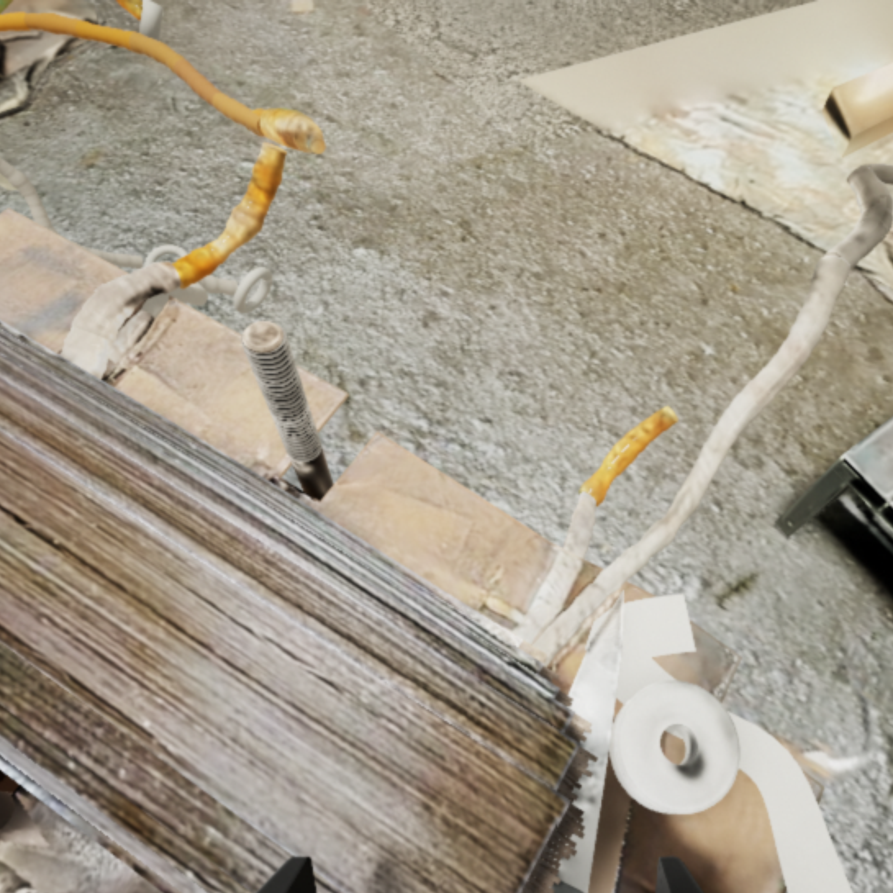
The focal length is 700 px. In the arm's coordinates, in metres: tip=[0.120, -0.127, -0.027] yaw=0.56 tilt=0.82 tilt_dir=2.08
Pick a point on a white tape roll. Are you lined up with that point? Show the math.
White tape roll: pixel (638, 757)
Spot straight below the gripper: (488, 871)
Error right in the image ~ 0.043 m
Error up in the image ~ 0.025 m
Image right, in the arm's axes = (cos(yaw), sin(yaw)) = (cos(0.56), sin(0.56)) = (0.847, 0.531)
Image up, in the arm's axes = (-sin(yaw), cos(yaw)) = (-0.531, 0.847)
Move = error right * image right + error up * image up = 0.043 * (0.847, 0.531) + 0.025 * (-0.531, 0.847) = (0.023, 0.044) m
Target = tip + move = (0.120, -0.127) + (0.023, 0.044) = (0.143, -0.083) m
Distance to move = sqrt(0.023**2 + 0.044**2) = 0.050 m
Lined up (within 0.02 m)? 0.050 >= 0.02, so no
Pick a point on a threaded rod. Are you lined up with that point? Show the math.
Threaded rod: pixel (313, 467)
Spot straight below the gripper: (488, 871)
Error right in the image ~ -0.067 m
Error up in the image ~ 0.120 m
Image right, in the arm's axes = (cos(yaw), sin(yaw)) = (cos(0.56), sin(0.56)) = (0.847, 0.531)
Image up, in the arm's axes = (-sin(yaw), cos(yaw)) = (-0.531, 0.847)
Move = error right * image right + error up * image up = -0.067 * (0.847, 0.531) + 0.120 * (-0.531, 0.847) = (-0.120, 0.066) m
Target = tip + move = (0.120, -0.127) + (-0.120, 0.066) = (0.000, -0.061) m
Distance to move = sqrt((-0.120)**2 + 0.066**2) = 0.137 m
Lined up (within 0.02 m)? 0.137 >= 0.02, so no
